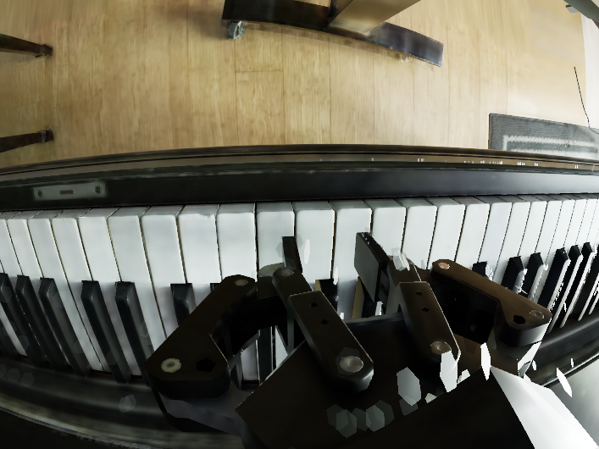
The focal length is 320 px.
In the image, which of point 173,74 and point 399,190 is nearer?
point 399,190

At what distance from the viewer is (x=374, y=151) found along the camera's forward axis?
0.253 metres

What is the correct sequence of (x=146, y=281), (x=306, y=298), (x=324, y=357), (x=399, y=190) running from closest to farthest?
1. (x=324, y=357)
2. (x=306, y=298)
3. (x=146, y=281)
4. (x=399, y=190)

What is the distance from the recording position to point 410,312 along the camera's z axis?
0.093 metres

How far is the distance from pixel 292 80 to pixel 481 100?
26.36 inches

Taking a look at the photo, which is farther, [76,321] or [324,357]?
[76,321]

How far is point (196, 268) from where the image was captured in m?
0.191

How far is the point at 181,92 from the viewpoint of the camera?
0.814 m

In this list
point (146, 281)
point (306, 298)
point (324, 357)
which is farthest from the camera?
point (146, 281)

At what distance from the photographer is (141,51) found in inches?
29.59

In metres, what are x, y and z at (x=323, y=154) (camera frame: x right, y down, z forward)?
(0.018, -0.052, 0.231)

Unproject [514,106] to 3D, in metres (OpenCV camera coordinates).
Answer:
(0.824, -0.428, 0.946)

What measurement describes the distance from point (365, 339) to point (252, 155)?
169 millimetres

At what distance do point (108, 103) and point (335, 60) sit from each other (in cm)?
70.0

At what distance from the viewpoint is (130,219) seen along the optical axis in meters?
0.173

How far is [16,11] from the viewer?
0.599 m

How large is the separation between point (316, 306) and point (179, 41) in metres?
0.933

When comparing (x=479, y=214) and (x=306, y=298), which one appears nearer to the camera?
(x=306, y=298)

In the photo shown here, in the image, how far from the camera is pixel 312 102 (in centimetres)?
87.3

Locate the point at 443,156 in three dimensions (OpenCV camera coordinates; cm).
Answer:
(12.1, -5.5, 24.2)

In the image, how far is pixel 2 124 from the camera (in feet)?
2.403

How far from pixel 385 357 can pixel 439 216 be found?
0.464 ft

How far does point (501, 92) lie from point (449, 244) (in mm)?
1076
